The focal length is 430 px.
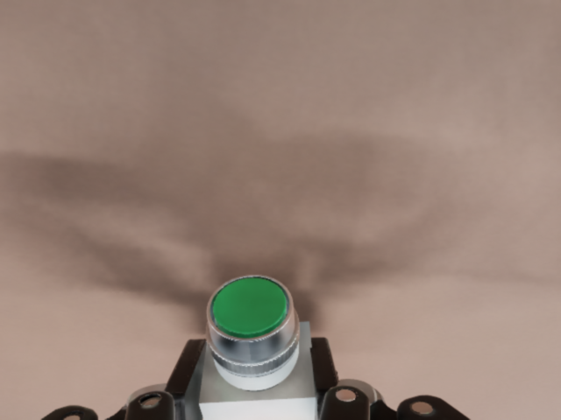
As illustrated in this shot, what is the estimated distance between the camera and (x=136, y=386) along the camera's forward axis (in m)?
0.20

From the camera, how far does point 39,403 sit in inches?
8.09

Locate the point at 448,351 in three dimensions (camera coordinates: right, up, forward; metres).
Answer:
(0.072, -0.060, 0.185)

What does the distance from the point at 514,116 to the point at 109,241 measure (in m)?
0.13

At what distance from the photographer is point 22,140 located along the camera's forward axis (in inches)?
4.73

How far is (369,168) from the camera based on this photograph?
0.418 feet

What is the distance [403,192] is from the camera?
13.3 centimetres

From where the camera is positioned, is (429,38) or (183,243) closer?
(429,38)

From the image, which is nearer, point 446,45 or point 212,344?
point 446,45

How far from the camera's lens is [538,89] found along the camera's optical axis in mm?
113

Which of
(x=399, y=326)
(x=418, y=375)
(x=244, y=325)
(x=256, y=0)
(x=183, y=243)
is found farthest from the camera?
(x=418, y=375)

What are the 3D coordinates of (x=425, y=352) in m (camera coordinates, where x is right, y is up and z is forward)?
(0.062, -0.061, 0.185)

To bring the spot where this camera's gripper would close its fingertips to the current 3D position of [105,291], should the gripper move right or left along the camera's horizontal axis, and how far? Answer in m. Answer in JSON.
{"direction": "left", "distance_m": 0.057}

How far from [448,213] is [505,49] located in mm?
52

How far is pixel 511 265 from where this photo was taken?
0.15m

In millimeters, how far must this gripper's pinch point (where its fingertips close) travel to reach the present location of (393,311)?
54

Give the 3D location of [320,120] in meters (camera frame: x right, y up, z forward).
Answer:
(0.011, 0.024, 0.118)

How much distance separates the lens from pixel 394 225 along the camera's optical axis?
141mm

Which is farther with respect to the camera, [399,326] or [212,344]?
[399,326]

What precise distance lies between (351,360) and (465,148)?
0.350ft

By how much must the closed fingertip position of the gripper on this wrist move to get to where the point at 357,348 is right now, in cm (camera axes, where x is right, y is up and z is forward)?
(3.9, -0.1, 2.3)

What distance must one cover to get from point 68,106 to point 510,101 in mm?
117

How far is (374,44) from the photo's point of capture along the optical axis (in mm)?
106

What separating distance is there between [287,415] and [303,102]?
97 millimetres

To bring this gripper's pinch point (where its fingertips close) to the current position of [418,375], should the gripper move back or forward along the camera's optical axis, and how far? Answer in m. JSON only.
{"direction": "forward", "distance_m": 0.036}

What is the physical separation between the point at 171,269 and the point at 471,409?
0.547 feet

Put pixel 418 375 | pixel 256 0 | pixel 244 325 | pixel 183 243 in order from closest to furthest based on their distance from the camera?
pixel 256 0 < pixel 244 325 < pixel 183 243 < pixel 418 375
